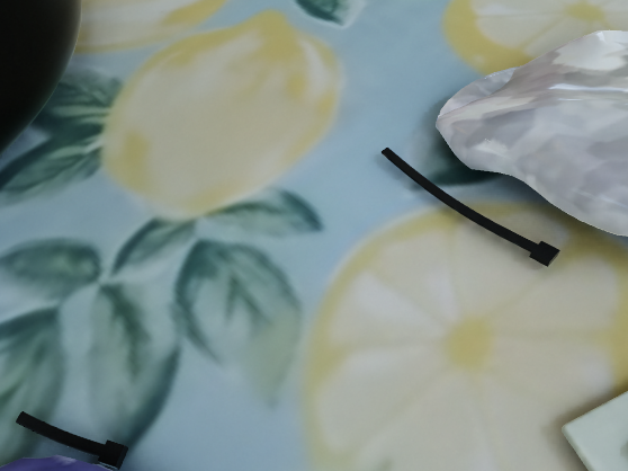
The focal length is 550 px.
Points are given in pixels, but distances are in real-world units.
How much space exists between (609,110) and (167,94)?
4.71 inches

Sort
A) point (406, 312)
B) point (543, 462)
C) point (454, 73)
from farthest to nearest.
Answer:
point (454, 73)
point (406, 312)
point (543, 462)

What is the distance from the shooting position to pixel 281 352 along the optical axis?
0.11 metres

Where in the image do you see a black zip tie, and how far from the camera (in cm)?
[547, 252], 11.4 cm

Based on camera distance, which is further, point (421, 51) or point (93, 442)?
point (421, 51)

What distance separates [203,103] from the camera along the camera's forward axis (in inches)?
6.41

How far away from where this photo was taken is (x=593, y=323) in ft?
0.35

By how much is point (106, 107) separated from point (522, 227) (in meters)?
0.12

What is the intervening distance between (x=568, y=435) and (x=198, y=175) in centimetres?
10.3

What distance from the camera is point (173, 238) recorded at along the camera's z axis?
133 millimetres

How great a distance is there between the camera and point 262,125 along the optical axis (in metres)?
0.15

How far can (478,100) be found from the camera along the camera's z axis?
14.0cm

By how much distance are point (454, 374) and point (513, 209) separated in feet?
0.14

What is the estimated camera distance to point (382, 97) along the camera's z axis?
155 mm

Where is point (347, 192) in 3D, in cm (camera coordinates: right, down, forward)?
(0.8, -1.1, 13.5)

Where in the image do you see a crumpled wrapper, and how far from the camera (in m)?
[595, 157], 0.107 m

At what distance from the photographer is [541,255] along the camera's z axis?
0.11 metres

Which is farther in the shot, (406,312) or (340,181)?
(340,181)

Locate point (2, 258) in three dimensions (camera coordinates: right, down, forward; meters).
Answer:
(-0.077, 0.006, 0.135)
